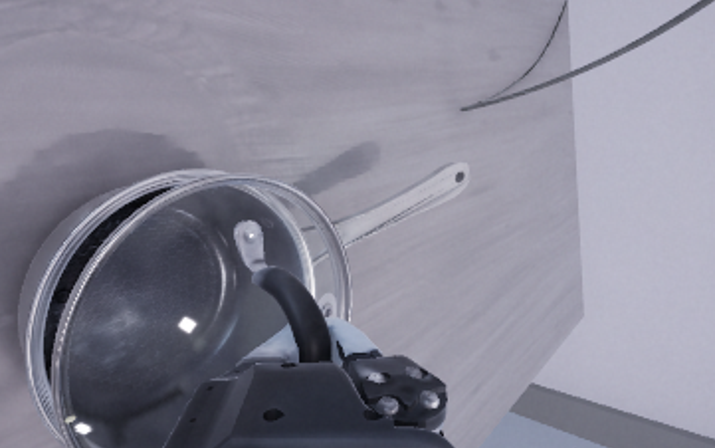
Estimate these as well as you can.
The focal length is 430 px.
The camera's distance to the spot at pixel [306, 310] comes out to six inches.
The camera's distance to the spot at pixel [381, 64] comes out to eighteen inches.
The camera's distance to the spot at pixel [129, 207] comes out to eleven inches.
The camera's distance to the spot at pixel [38, 187] comes out to nine inches.
The camera's distance to the spot at pixel [294, 375] comes out to four inches.
The camera's distance to the spot at pixel [327, 409] comes out to four inches.
The distance from the camera to the spot at pixel [466, 425] is twenty-four inches.
